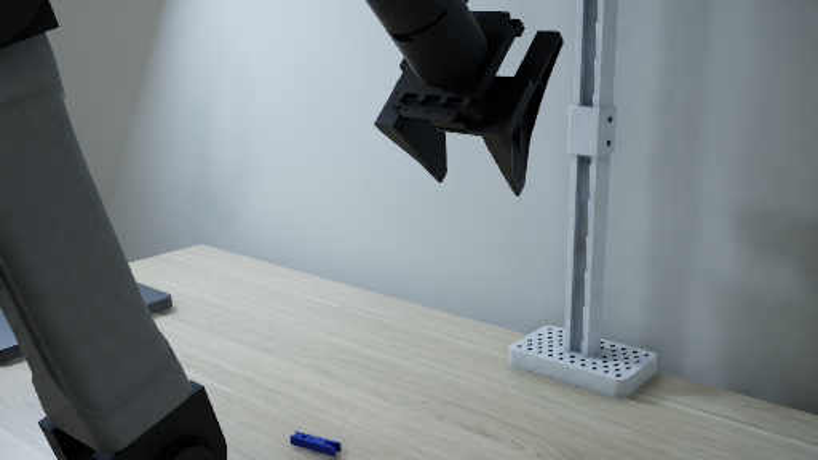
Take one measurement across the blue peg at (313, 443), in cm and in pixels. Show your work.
True size ≈ 4.3 cm
Edges: (290, 438), (340, 450)
Apparent size = √((340 - 290)² + (450 - 438)²) = 51 px
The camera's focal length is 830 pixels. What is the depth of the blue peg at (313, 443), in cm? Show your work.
Depth = focal length · true size / apparent size = 830 · 4.3 / 51 = 70.0 cm
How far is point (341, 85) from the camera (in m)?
1.073
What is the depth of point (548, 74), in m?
0.612
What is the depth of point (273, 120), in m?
1.172
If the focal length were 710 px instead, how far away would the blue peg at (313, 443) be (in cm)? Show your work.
Depth = focal length · true size / apparent size = 710 · 4.3 / 51 = 59.9 cm
